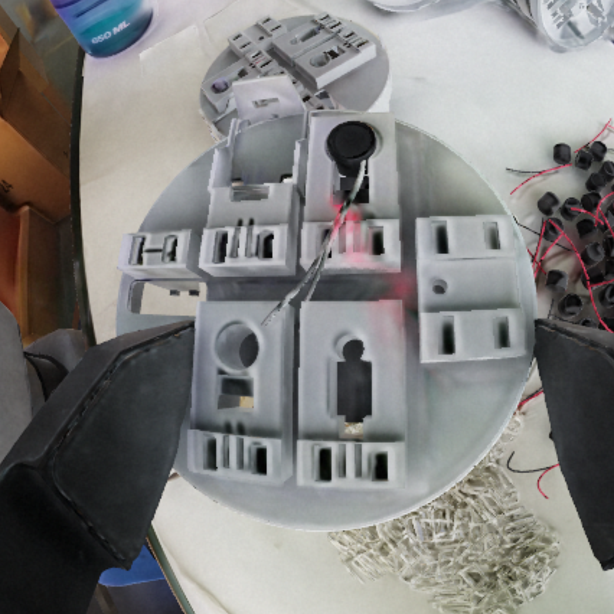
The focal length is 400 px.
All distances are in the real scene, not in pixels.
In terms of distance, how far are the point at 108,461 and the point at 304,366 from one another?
0.136 feet

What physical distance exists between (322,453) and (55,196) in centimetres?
144.6

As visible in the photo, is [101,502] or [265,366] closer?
[101,502]

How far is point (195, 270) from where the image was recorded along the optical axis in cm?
9.3

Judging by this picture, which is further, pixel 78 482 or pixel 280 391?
pixel 280 391

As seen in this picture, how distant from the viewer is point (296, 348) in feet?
0.290

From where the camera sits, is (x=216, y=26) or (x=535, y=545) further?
(x=216, y=26)

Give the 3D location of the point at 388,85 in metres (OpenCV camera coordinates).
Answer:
(0.038, -0.107, 0.171)

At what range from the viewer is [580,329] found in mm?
63

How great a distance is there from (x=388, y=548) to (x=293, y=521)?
0.118 m

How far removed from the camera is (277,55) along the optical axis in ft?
0.619

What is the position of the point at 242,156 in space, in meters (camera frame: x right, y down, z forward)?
(-0.018, -0.040, 0.101)

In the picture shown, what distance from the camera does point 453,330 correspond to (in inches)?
2.92

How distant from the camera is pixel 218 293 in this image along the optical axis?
95 mm

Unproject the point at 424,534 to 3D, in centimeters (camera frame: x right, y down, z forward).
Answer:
(5.1, 11.1, 16.6)

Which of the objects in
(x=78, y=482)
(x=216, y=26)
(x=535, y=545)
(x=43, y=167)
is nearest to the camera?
(x=78, y=482)

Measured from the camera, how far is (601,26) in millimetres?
199

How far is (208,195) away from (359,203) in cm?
4.2

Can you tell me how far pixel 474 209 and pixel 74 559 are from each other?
0.105 meters

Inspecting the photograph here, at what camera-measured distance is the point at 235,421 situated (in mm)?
81

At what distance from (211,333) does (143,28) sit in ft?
1.182

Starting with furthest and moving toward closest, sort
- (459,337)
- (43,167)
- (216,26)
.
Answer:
1. (43,167)
2. (216,26)
3. (459,337)

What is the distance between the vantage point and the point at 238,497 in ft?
0.279
